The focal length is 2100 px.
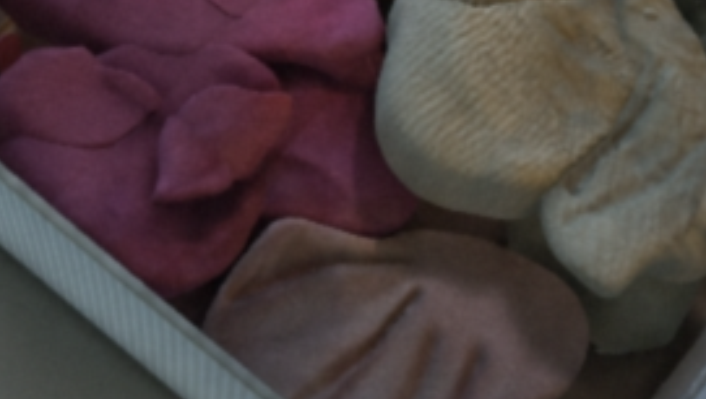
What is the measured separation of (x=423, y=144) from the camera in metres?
0.883

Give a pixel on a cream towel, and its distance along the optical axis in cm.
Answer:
(670, 168), 91.0 cm

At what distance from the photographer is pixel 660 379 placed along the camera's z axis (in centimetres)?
99.8

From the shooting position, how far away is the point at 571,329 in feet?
3.038

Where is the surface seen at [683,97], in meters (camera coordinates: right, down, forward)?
(0.143, -0.044, 0.915)

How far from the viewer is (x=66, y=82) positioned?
90.1cm

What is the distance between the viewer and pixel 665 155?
2.988 ft

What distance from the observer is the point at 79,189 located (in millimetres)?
885

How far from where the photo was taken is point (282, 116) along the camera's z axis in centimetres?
88.7

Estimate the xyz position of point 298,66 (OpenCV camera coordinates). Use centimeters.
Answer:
(-2.4, -5.8, 91.4)

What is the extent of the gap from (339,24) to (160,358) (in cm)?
16.7

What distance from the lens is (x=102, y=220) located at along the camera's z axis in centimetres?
88.0

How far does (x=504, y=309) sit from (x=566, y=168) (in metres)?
0.069
